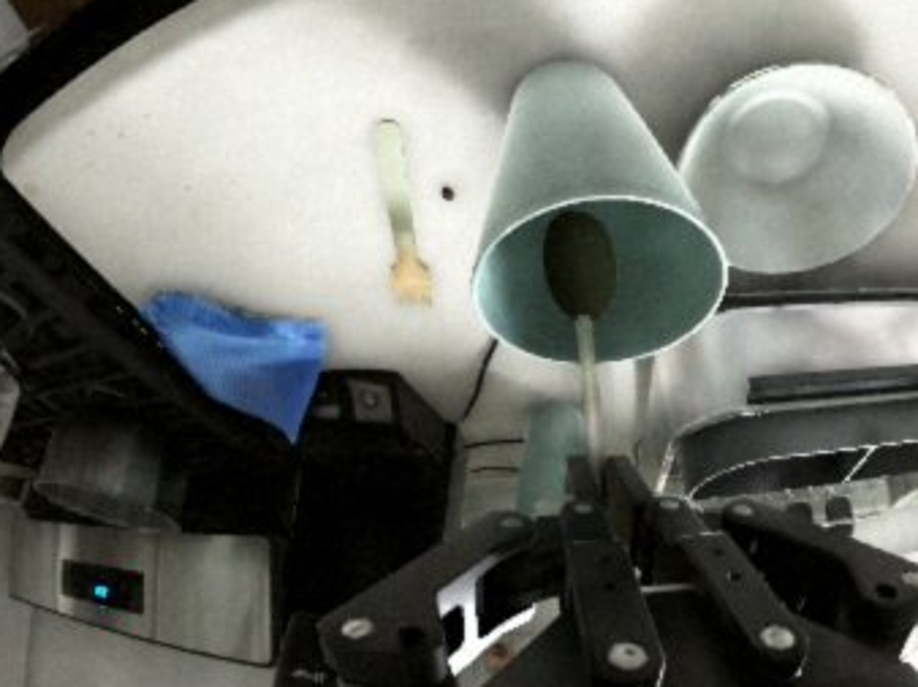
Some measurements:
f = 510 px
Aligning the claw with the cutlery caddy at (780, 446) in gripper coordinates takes 115 mm to the right and 13 mm down.
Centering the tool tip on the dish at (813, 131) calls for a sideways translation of 142 mm to the right.
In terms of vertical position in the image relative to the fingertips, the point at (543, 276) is further up.
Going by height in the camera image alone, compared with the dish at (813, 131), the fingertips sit lower.
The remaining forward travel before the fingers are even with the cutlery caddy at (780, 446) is 69 mm.
